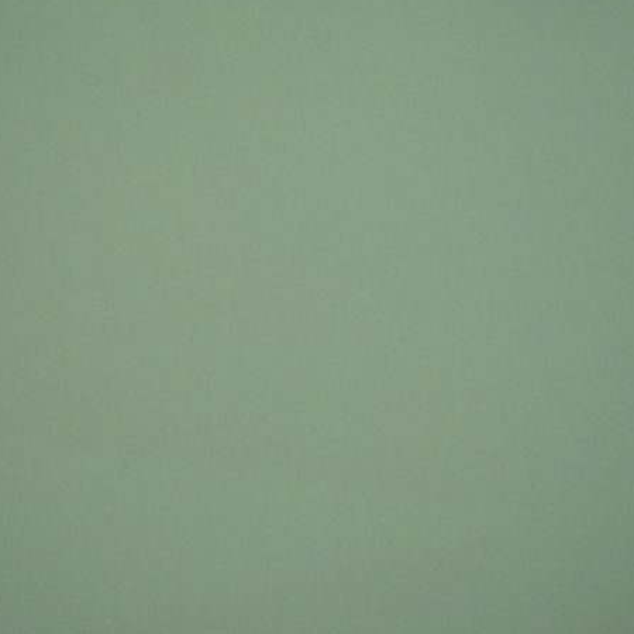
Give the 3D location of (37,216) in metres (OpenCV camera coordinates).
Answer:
(-0.028, -0.010, 0.361)

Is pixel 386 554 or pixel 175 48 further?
pixel 175 48

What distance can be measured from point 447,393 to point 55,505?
4.0 cm

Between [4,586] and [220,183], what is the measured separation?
0.178ft

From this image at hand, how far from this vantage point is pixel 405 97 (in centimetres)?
37.3

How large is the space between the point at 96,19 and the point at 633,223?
6.2 centimetres

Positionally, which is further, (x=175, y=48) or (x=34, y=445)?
(x=175, y=48)

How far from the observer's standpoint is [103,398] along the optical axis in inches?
13.62

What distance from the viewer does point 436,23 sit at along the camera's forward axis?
0.38 m

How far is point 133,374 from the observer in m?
0.35

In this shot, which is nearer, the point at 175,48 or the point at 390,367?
the point at 390,367

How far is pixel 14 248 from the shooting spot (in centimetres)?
35.8

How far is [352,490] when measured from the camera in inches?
13.38

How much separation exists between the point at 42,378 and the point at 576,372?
0.05 metres

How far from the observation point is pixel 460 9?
1.252 feet

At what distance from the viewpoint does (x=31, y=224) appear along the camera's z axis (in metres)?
0.36

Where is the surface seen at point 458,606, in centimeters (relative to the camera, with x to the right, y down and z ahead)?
(1.3, 2.7, 33.2)

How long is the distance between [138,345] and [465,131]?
0.04m

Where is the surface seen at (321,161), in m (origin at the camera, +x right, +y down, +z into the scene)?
(0.001, -0.016, 0.367)

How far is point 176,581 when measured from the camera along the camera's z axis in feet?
1.09
